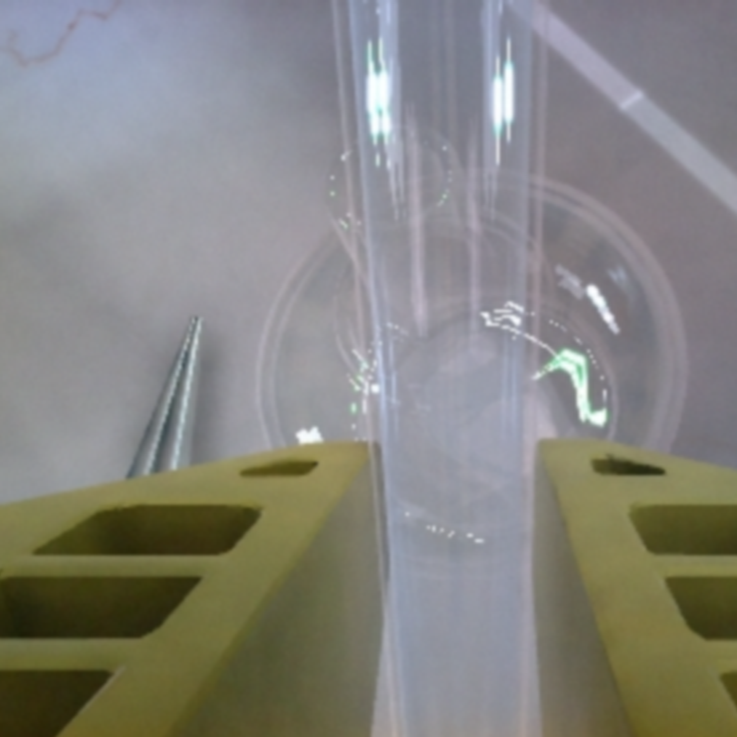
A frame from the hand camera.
* **distance from fingertips to the pliers:** 16.2 cm
